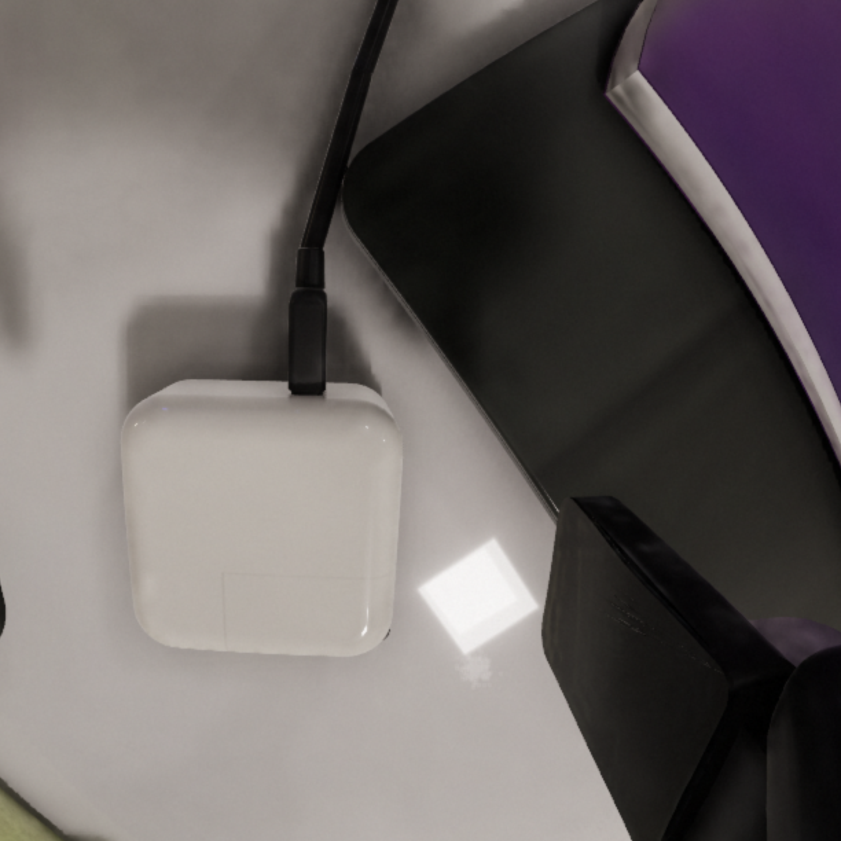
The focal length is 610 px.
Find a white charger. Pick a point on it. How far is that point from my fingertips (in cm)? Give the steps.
Where the fingertips would meet: pixel (260, 541), depth: about 7.7 cm
White charger: pixel (264, 551), depth: about 9.2 cm
Forward = object depth - fingertip depth = 9.2 - 7.7 = 1.5 cm
Right of the fingertips: about -0.1 cm
Down from the fingertips: about 0.5 cm
Straight-line distance = sqrt(forward^2 + right^2 + down^2) = sqrt(1.5^2 + (-0.1)^2 + 0.5^2) = 1.6 cm
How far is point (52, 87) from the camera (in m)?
0.102
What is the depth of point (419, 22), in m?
0.101
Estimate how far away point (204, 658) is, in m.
0.128
